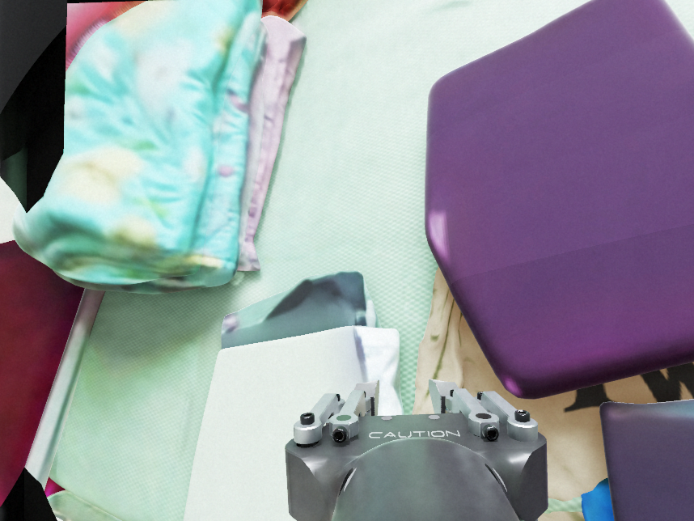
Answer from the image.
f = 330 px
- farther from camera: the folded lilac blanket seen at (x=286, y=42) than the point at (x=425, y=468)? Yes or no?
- yes
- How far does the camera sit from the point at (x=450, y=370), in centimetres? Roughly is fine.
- It's roughly 28 cm from the lens.
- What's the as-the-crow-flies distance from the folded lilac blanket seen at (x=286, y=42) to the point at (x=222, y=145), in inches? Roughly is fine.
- Best guess: 10 in.
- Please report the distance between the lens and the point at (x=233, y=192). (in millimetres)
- The depth is 499 mm.
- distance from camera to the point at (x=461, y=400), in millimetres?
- The depth is 129 mm.
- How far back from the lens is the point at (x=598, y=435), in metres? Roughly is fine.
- 0.21 m or so.
